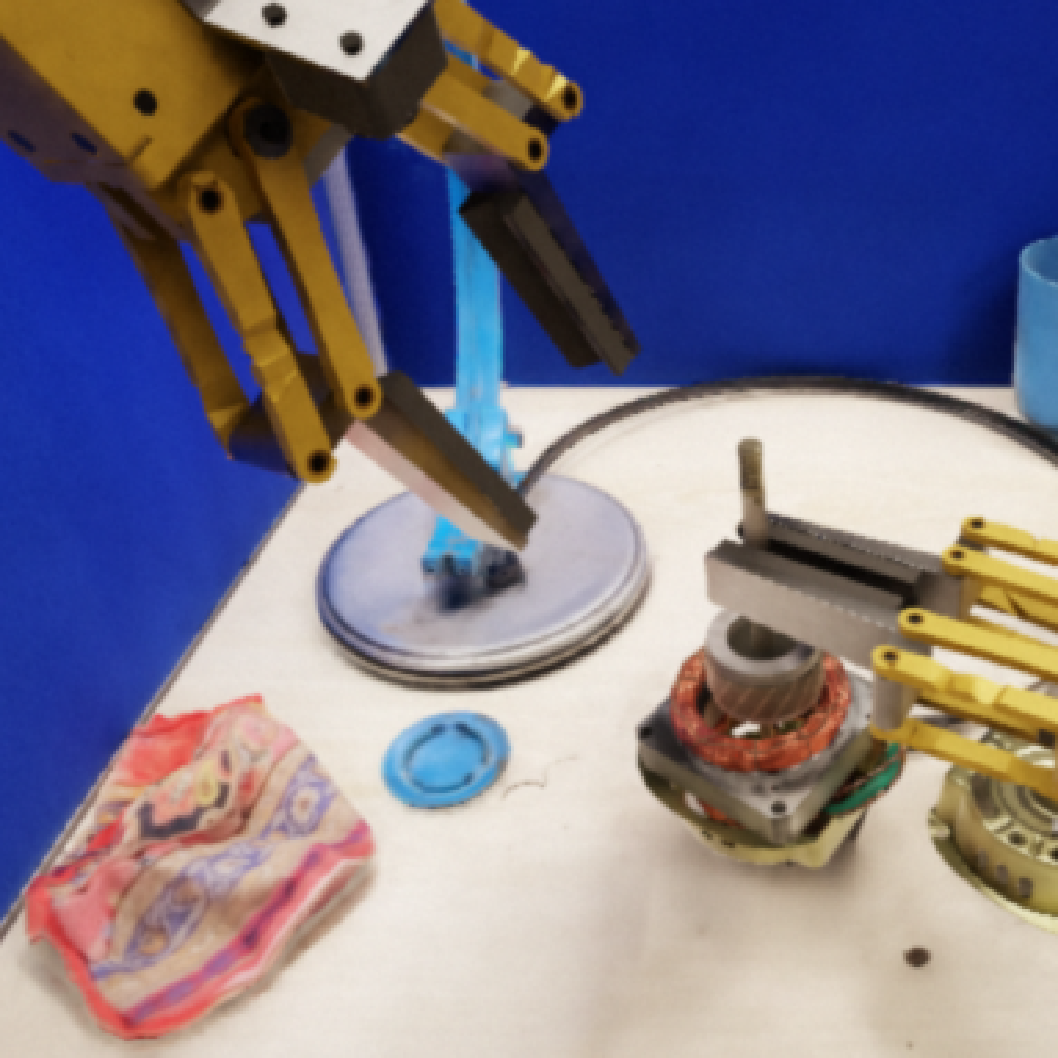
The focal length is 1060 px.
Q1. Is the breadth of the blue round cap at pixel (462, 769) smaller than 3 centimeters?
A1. no

